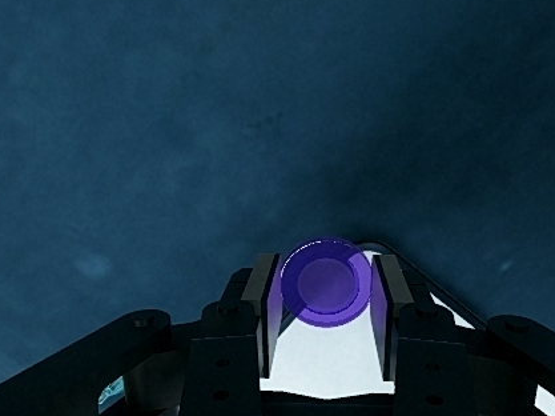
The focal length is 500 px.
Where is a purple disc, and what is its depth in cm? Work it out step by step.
Position in the image: (324, 264)
Edge pixels: (281, 282), (372, 282)
Size in pixels = 372 - 281 = 91 px
Real size ≈ 2.8 cm
Depth = focal length * real size / size in pixels = 500 * 2.8 / 91 = 15.4 cm
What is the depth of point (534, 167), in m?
0.19
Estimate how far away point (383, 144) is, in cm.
19.5
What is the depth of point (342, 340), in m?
0.22
